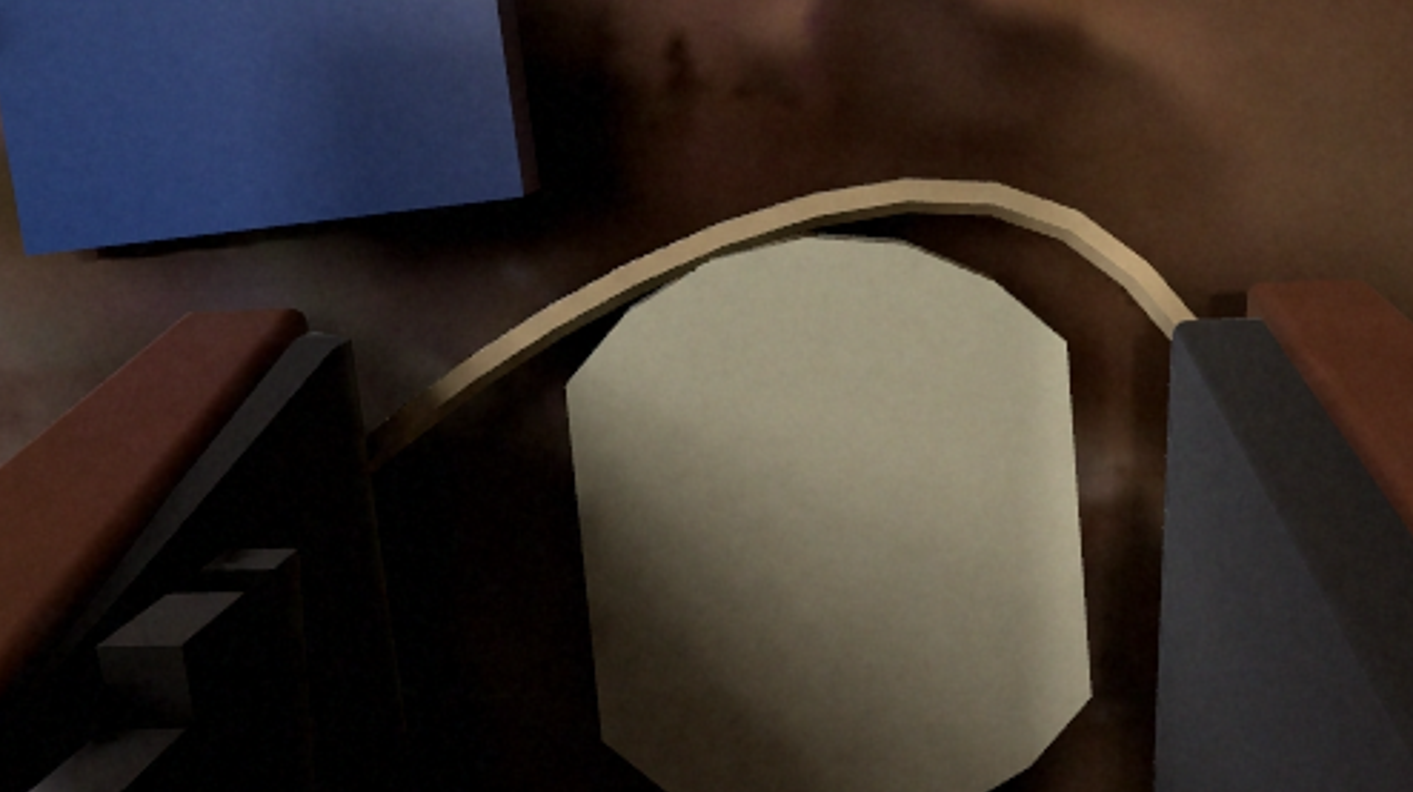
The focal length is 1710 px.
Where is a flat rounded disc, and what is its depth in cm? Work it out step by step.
Location: (745, 661)
Edges: (598, 687), (1117, 240)
Span in pixels = sqrt((1117 - 598)**2 + (687 - 240)**2) = 685 px
Actual span ~ 2.6 cm
Depth = focal length * actual span / span in pixels = 1710 * 2.6 / 685 = 6.5 cm
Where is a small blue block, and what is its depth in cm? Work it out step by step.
Location: (341, 90)
Edges: (0, 116), (521, 54)
Span in pixels = sqrt((521 - 0)**2 + (116 - 54)**2) = 525 px
Actual span ~ 1.9 cm
Depth = focal length * actual span / span in pixels = 1710 * 1.9 / 525 = 6.2 cm
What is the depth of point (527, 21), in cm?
6.6
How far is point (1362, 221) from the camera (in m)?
0.067
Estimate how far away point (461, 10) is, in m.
0.061
